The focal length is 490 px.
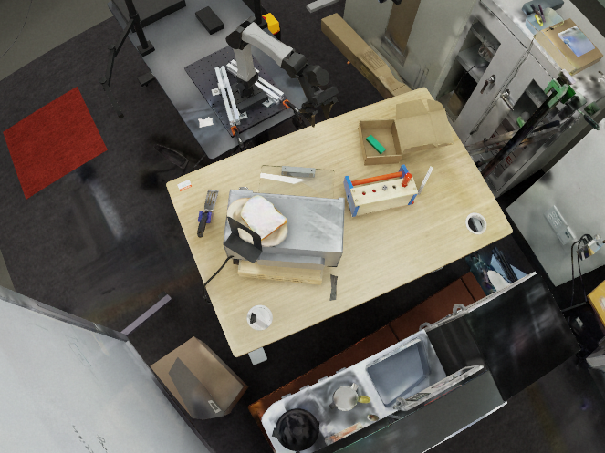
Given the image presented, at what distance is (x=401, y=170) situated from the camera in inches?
73.27

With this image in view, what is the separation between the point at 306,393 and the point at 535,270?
5.786ft

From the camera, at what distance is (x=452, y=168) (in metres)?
1.960

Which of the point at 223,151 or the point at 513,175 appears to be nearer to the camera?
the point at 223,151

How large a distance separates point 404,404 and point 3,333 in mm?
1087

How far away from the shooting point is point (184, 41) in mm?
2197

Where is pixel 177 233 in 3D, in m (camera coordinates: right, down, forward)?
(-0.695, 0.037, 2.640)

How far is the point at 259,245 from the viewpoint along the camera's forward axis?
1.502 m

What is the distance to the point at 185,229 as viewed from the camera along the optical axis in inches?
72.01

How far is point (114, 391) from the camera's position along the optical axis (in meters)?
1.531

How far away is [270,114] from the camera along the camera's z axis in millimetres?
2051

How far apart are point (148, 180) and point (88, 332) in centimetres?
118.3

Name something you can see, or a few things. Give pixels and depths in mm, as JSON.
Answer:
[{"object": "cardboard box", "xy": [418, 134], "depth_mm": 1896}, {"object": "dark grey bracket", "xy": [237, 245], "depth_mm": 1548}]

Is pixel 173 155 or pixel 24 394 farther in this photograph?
pixel 173 155

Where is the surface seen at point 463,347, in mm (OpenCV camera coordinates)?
(497, 366, 1403)

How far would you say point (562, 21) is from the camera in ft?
6.175

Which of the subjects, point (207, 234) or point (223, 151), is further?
point (223, 151)

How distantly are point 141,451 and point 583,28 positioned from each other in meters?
2.564
